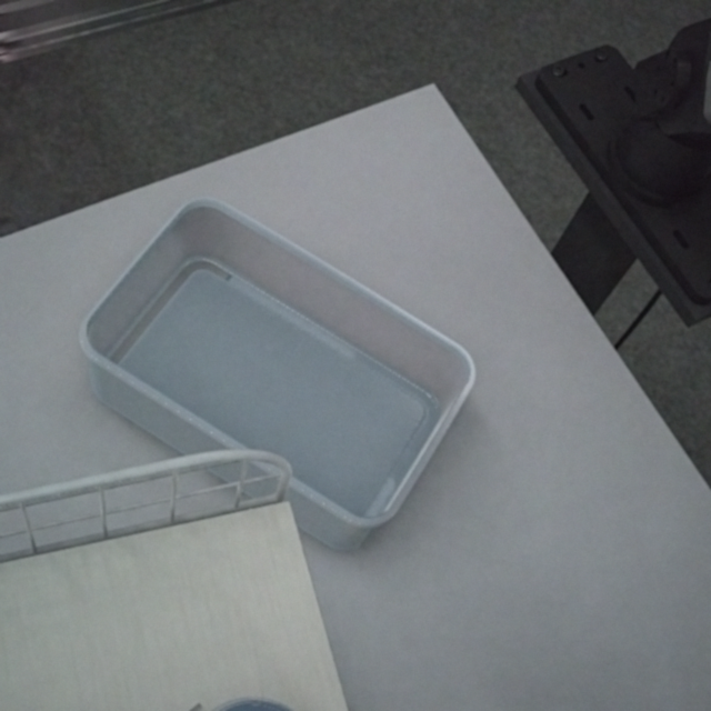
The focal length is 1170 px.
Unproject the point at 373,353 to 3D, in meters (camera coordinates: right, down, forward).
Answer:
(0.011, -0.001, 0.696)

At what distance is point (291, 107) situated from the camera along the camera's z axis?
1570 millimetres

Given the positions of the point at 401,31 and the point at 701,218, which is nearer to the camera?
the point at 701,218

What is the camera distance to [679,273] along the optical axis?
2.455 feet

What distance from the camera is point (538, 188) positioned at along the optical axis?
5.199ft

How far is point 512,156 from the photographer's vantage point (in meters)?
1.601

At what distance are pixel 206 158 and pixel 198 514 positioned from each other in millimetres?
1125

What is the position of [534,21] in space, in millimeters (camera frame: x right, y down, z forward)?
(264, -490, 1720)

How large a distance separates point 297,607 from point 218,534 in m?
0.039

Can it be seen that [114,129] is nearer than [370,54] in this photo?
Yes

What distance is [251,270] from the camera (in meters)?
0.696

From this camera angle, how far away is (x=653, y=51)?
68.35 inches

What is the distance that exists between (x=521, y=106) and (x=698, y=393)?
18.66 inches

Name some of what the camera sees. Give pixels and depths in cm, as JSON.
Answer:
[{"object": "clear plastic food container", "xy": [346, 361], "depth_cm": 69.4}]

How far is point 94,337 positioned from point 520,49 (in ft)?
3.950

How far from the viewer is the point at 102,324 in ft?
2.077

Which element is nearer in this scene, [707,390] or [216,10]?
[707,390]

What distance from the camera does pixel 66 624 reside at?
0.401 meters
